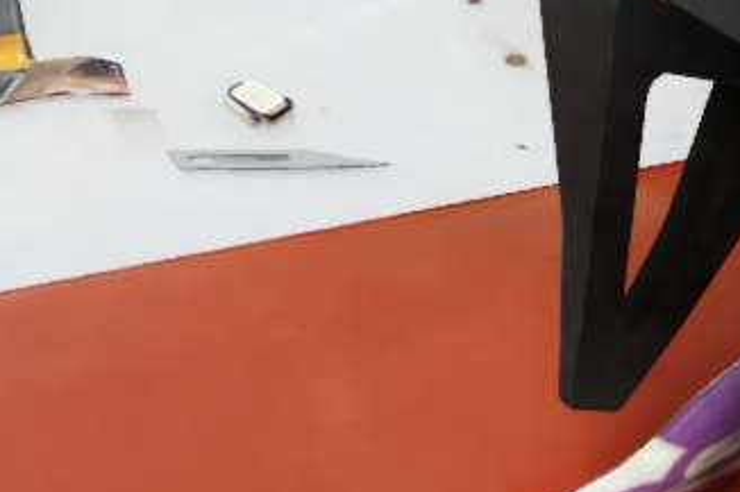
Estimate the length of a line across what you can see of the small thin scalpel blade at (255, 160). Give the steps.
True size ≈ 3.9 cm
Edge pixels: (173, 160), (378, 160)
Size in pixels = 378 - 173 = 205 px
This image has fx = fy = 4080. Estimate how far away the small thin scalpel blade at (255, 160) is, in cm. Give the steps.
Depth = focal length · true size / size in pixels = 4080 · 3.9 / 205 = 77.6 cm
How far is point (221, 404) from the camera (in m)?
0.710
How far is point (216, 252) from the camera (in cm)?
74.2
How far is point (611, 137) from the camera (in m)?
0.651
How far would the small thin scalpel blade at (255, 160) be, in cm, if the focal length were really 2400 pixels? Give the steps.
Depth = focal length · true size / size in pixels = 2400 · 3.9 / 205 = 45.7 cm
